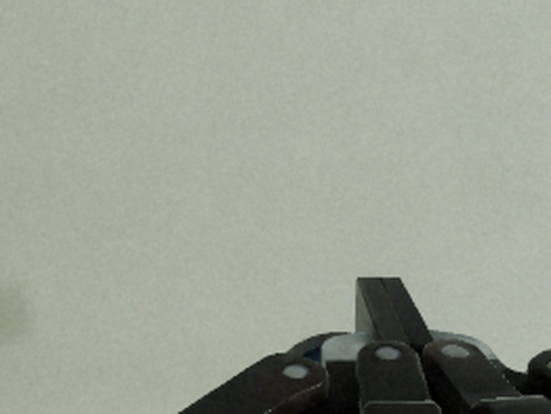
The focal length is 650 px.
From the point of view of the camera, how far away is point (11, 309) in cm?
27.7

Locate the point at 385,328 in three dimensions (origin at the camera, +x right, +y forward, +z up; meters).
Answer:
(0.024, 0.140, -0.026)

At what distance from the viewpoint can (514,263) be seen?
0.27 m

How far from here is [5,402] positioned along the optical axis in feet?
0.95

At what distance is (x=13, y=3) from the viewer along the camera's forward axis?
0.796ft

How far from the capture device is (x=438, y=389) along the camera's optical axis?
0.390 ft

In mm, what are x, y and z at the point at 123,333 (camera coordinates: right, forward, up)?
(-66, 280, -54)

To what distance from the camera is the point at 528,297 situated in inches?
10.85

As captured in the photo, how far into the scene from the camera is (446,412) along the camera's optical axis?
11.5 cm

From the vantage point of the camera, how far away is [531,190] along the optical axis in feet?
0.86

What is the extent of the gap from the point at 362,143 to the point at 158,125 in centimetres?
8.0

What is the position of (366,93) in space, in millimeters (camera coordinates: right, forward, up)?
(35, 252, 44)

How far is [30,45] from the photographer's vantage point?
0.810 feet

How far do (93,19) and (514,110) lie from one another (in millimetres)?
164
